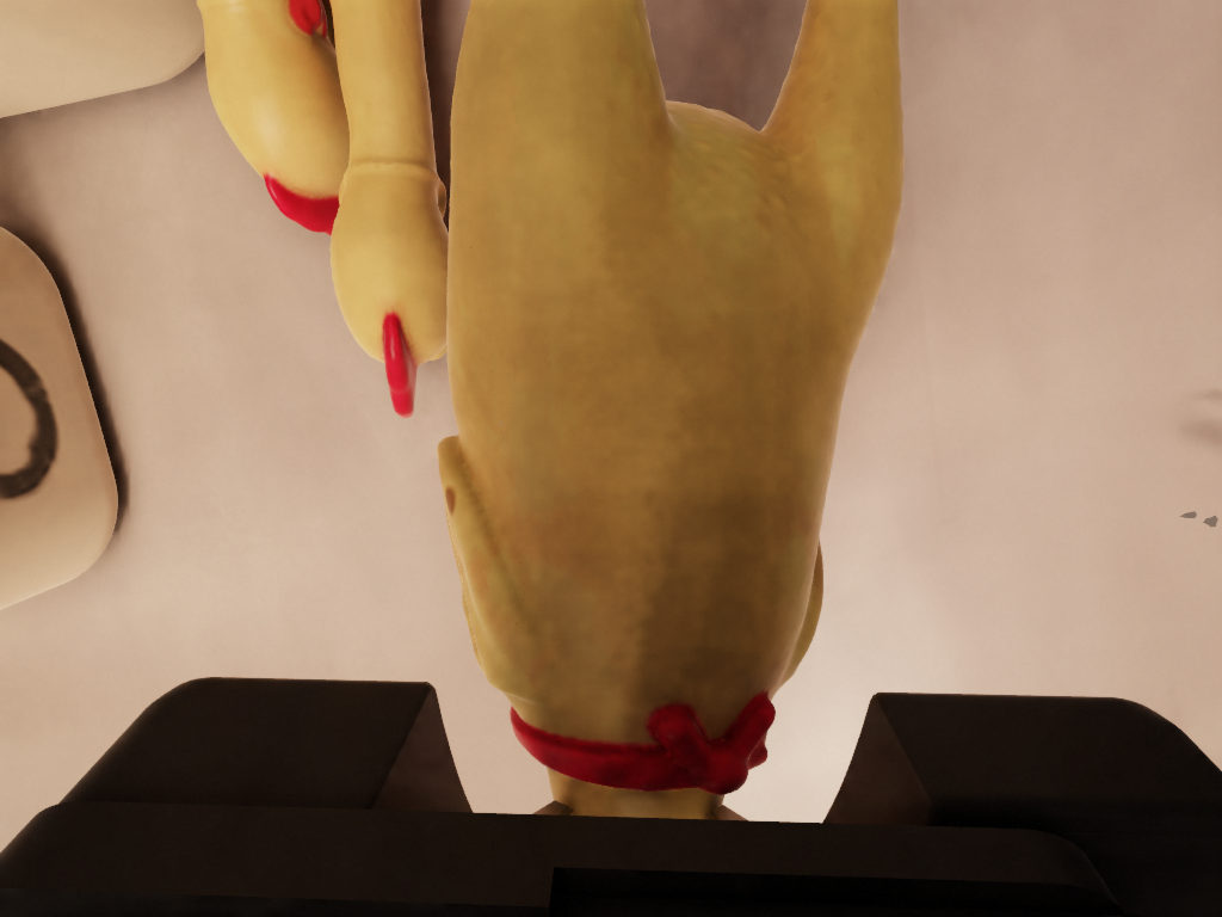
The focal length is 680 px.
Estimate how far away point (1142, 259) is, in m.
0.200
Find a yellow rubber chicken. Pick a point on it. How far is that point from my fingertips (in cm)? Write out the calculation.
Where the fingertips would meet: at (632, 807), depth ≈ 14.7 cm
Yellow rubber chicken: at (690, 388), depth ≈ 10.3 cm
Ahead = object depth − fingertip depth = 10.3 − 14.7 = -4.4 cm
Right of the fingertips ≈ 0.7 cm
Down from the fingertips ≈ -8.6 cm
Distance = √(ahead² + right² + down²) = √((-4.4)² + 0.7² + (-8.6)²) = 9.7 cm
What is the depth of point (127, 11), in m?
0.209
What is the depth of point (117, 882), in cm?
3.3
